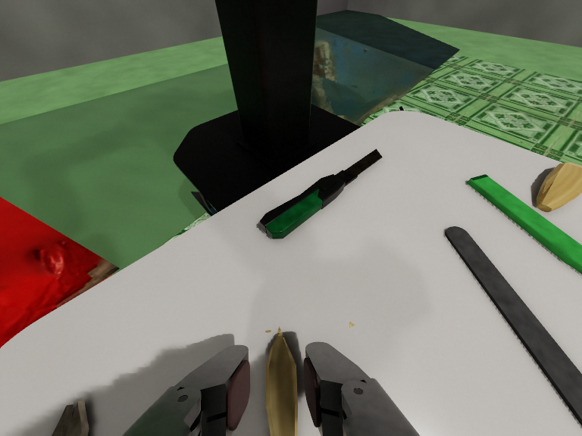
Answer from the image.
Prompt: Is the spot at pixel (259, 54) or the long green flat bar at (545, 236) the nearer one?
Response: the long green flat bar at (545, 236)

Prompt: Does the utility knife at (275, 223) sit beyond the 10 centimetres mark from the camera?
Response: yes

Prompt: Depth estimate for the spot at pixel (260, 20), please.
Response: about 32.7 centimetres

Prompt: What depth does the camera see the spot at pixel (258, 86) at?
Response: about 41.2 centimetres

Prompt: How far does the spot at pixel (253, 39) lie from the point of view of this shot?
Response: about 35.2 centimetres

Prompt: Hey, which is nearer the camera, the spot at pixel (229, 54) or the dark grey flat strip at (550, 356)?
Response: the dark grey flat strip at (550, 356)

